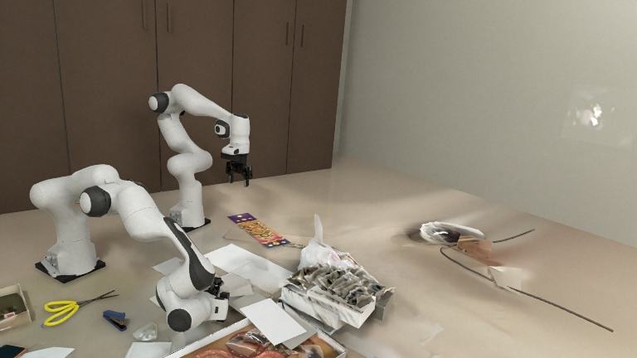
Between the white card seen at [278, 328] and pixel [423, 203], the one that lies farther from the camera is pixel [423, 203].
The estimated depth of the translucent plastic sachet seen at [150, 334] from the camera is 1.28 m.
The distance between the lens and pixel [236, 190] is 2.75 m.
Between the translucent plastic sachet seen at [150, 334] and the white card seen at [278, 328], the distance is 0.41 m.
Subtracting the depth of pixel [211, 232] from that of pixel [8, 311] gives -0.75 m.
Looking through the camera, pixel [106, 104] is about 2.24 m away.
